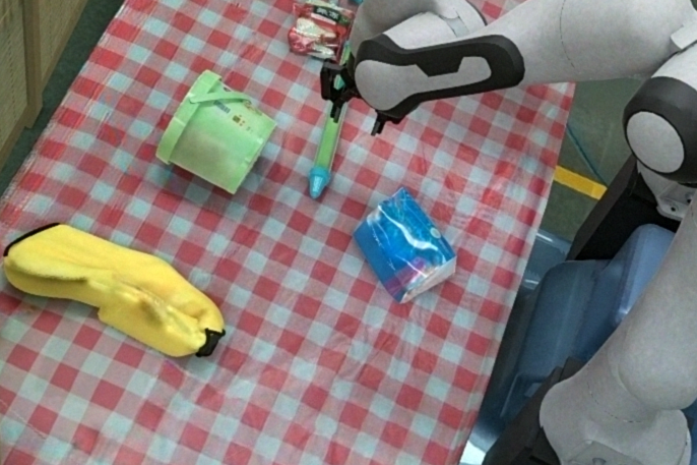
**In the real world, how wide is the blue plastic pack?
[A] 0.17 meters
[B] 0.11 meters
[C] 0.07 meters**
B

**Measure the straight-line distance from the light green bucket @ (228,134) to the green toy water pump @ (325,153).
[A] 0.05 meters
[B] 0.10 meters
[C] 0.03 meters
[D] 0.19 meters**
D

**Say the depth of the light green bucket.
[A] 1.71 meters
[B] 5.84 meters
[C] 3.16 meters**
A

